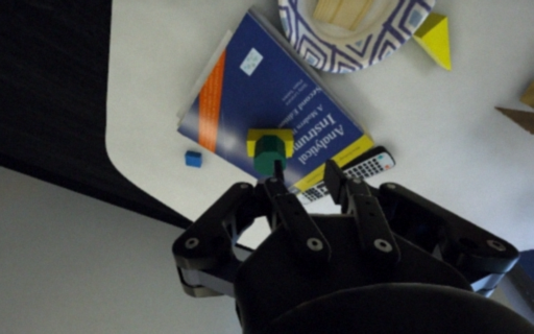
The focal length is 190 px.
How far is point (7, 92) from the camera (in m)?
1.18
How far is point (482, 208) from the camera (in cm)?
45.9
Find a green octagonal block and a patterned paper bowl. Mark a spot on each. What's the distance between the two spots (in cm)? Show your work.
Green octagonal block: at (264, 159), depth ≈ 23.0 cm
Patterned paper bowl: at (388, 25), depth ≈ 21.2 cm
Offset across the image ≈ 19.9 cm
Depth offset = 23.0 - 21.2 = 1.8 cm
Straight-line distance = √(offset across the image² + depth offset²) = √(19.9² + 1.8²) = 20.0 cm
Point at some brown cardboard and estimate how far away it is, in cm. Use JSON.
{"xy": [524, 116], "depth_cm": 25.5}
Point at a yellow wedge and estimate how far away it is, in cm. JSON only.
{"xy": [435, 29], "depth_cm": 20.4}
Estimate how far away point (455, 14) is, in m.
0.22
